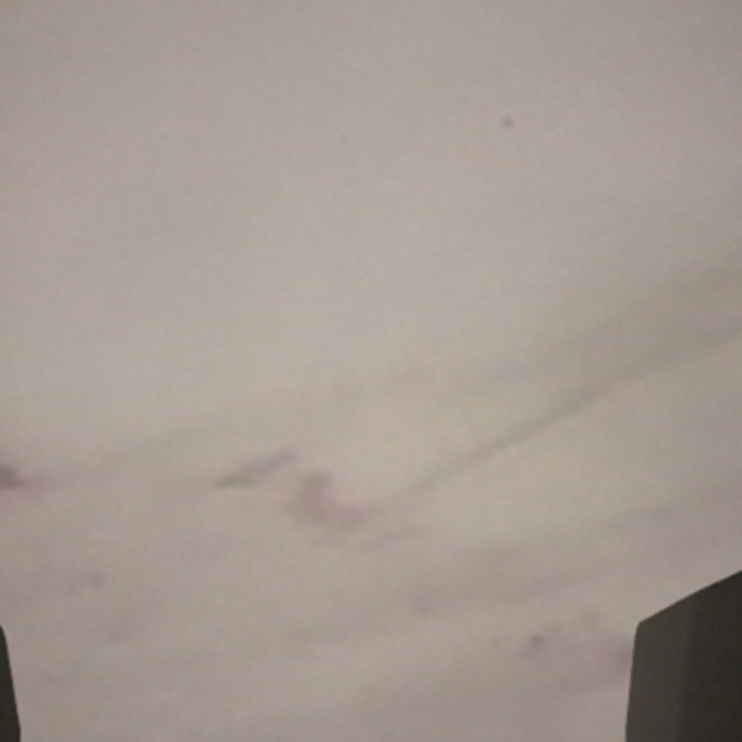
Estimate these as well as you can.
[request] Is the closest approach of the TCP's axis to pixel (x=601, y=314) within 5 cm?
[reply] no
[request] Measure the sideways offset of pixel (x=186, y=644) from the jaws. I need it in cm.
[reply] That's 4.8 cm to the left.
[request] Still short of pixel (x=186, y=644) after the jaws advance 44 cm straight ahead?
[reply] no
[request] Forward gap along the approach axis between gripper tips and pixel (x=601, y=314)? I need it in cm.
[reply] Close to 26.1 cm.
